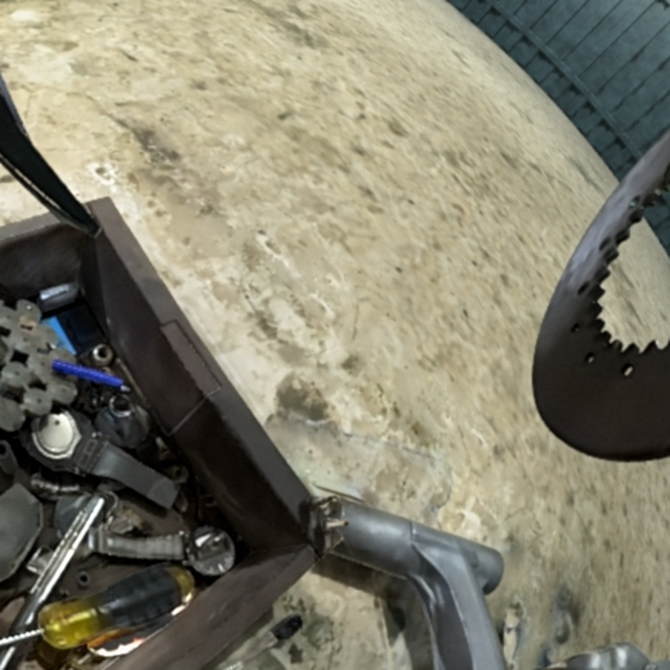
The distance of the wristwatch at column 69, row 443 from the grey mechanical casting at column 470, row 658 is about 37.0cm.
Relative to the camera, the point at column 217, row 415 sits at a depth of 27.6cm.
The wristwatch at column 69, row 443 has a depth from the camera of 26.3cm.
